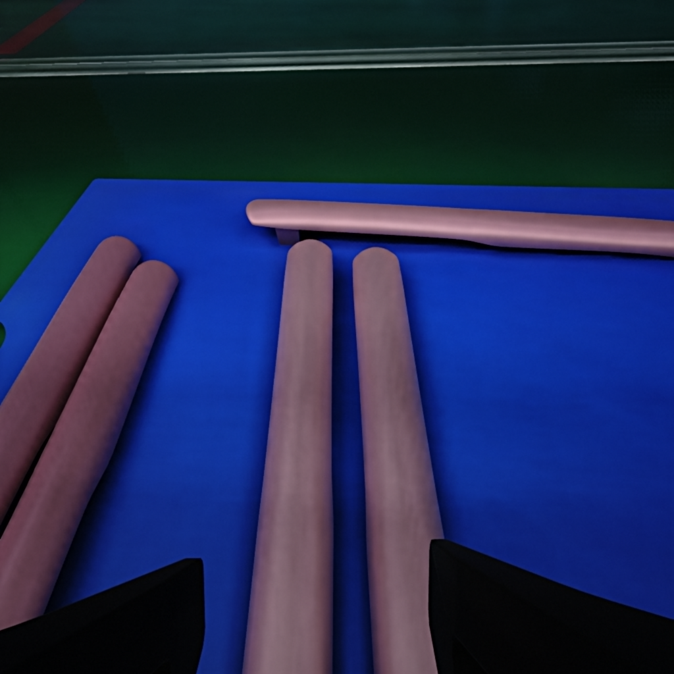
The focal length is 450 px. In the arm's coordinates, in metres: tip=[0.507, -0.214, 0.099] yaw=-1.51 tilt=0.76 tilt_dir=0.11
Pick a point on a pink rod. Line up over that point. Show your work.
Pink rod: pixel (278, 630)
Going straight down, the gripper lands at: (339, 641)
Offset right in the picture: about -0.019 m
Offset up in the picture: about 0.002 m
Picture right, in the arm's axes = (cos(yaw), sin(yaw)) = (cos(-1.51), sin(-1.51)) = (0.061, -0.998)
Picture up, in the arm's axes = (-sin(yaw), cos(yaw)) = (0.998, 0.061)
Move = offset right * picture right + offset up * picture up = -0.019 * (0.061, -0.998) + 0.002 * (0.998, 0.061) = (0.001, 0.019) m
Target = tip + move = (0.507, -0.214) + (0.001, 0.019) = (0.508, -0.195) m
Length of the move = sqrt(0.001^2 + 0.019^2) = 0.019 m
Lined up already (within 0.02 m)? 0.019 < 0.02, so yes
